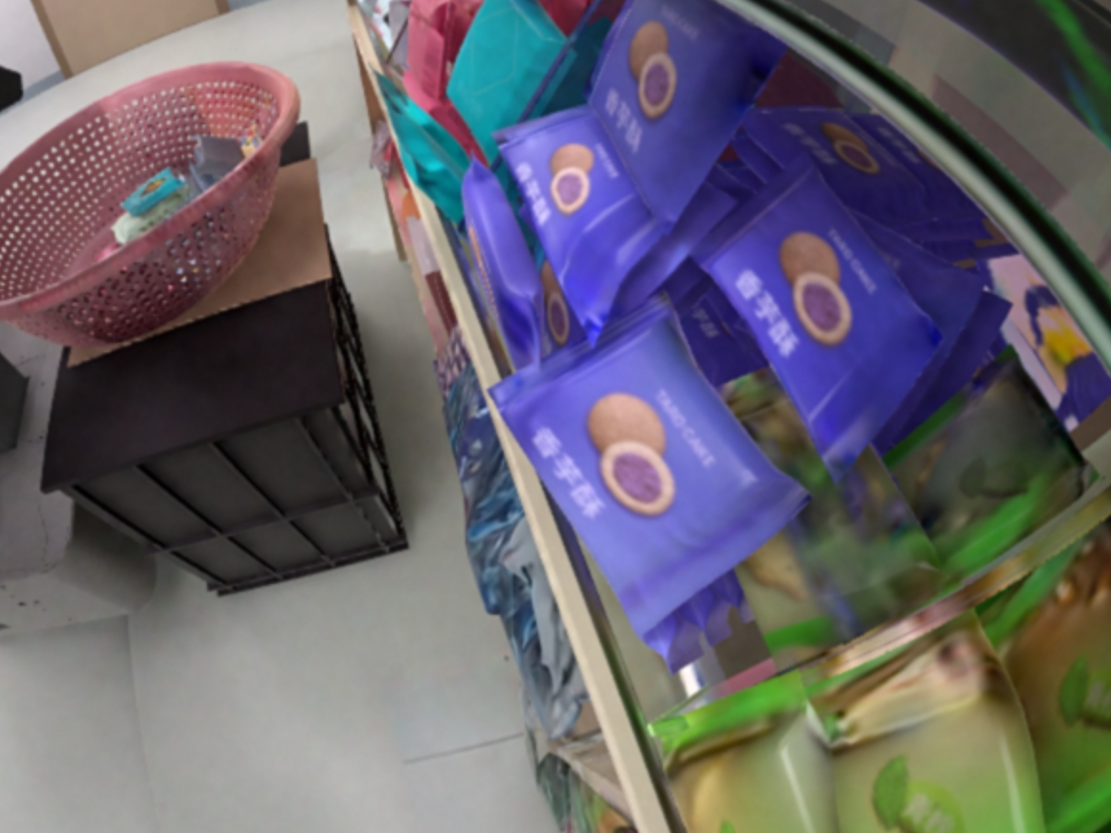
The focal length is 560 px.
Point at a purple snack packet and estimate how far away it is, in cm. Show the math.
Location: (640, 416)
Edge pixels: (564, 513), (730, 409)
Apparent span = sqrt((730 - 564)^2 + (513 - 409)^2) = 196 px
True span ≈ 5.5 cm
Distance from the camera = focal length * true span / apparent span = 560 * 5.5 / 196 = 15.7 cm
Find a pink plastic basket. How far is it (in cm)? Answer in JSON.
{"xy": [89, 324], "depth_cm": 36.5}
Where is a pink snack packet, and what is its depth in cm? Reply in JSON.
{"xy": [426, 46], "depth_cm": 27.6}
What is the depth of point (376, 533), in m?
0.670
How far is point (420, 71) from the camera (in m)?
0.296
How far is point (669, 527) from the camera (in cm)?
14.1
